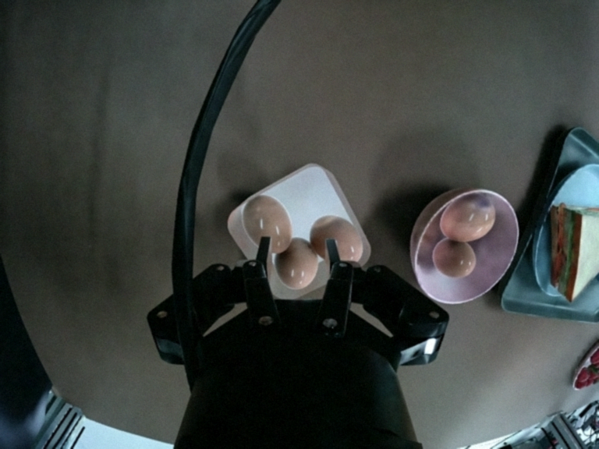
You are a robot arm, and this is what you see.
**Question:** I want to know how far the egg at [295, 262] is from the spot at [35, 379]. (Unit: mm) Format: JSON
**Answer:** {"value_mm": 566}

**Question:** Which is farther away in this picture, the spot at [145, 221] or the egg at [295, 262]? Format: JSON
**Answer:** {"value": "spot at [145, 221]"}

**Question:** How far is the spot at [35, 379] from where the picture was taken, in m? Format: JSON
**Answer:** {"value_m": 0.359}

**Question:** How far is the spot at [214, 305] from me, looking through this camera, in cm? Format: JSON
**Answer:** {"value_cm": 16.6}

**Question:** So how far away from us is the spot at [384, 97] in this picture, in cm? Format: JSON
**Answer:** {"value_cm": 24.8}

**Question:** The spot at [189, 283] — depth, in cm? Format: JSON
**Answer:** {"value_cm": 8.7}

